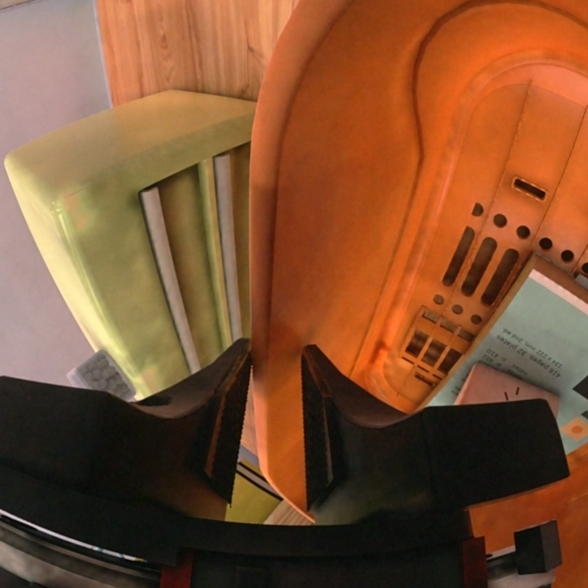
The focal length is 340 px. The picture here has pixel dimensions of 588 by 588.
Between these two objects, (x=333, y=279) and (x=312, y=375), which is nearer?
(x=312, y=375)

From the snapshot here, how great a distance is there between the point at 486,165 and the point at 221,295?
0.234 m

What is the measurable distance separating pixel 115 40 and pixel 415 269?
1.428ft

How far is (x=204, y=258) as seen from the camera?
0.268 meters

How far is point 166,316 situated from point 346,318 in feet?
0.467

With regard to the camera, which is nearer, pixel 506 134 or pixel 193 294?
pixel 506 134

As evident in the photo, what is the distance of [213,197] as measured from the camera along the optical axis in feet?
0.765

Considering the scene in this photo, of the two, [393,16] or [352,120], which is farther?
[352,120]

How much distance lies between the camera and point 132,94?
347 mm

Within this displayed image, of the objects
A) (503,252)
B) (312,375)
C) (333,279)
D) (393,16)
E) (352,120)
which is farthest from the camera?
(503,252)

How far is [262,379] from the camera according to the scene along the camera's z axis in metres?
0.136

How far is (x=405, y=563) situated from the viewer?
24 mm

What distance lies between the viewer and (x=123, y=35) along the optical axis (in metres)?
0.292

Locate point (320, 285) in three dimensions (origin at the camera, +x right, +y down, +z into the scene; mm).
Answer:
(10, -3, 127)

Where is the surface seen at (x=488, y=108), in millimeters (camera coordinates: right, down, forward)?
(103, -97, 142)

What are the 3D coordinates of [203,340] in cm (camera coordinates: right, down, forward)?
(-8.8, 4.5, 32.3)

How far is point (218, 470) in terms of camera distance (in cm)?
8.3

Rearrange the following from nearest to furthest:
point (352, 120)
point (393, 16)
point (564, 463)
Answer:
point (564, 463)
point (393, 16)
point (352, 120)

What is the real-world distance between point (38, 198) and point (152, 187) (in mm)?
71

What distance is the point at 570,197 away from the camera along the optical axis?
138 millimetres

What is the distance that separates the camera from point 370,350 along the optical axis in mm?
297

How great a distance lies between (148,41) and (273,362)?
36.9 cm

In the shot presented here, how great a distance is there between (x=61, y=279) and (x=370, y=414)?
270mm
